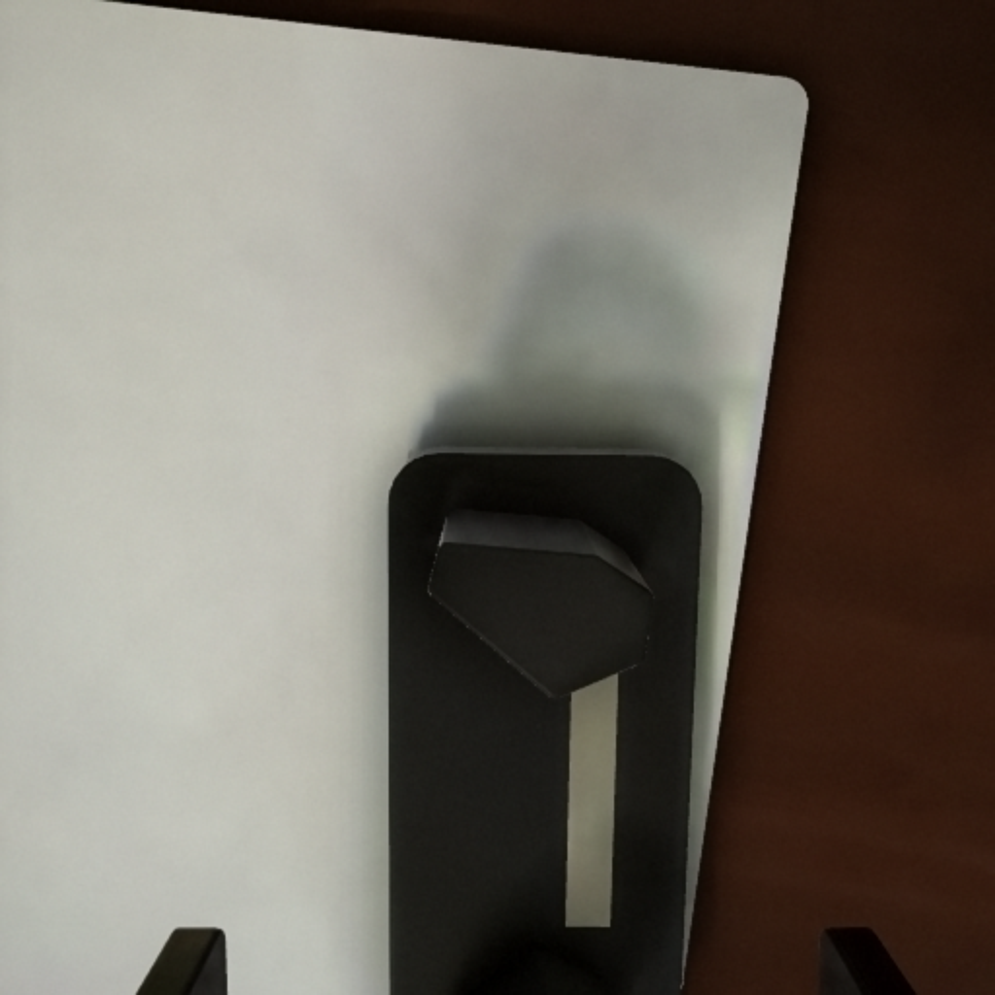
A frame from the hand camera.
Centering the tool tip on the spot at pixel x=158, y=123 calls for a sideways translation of 69 millimetres to the left.
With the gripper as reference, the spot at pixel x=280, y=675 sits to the left.
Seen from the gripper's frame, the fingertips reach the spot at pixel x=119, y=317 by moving 79 millimetres to the left, 98 millimetres up and 57 millimetres forward.
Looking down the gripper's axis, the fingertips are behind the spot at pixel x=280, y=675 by 57 millimetres.
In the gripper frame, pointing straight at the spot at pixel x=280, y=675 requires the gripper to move up.
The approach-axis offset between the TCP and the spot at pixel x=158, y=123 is 56 millimetres.
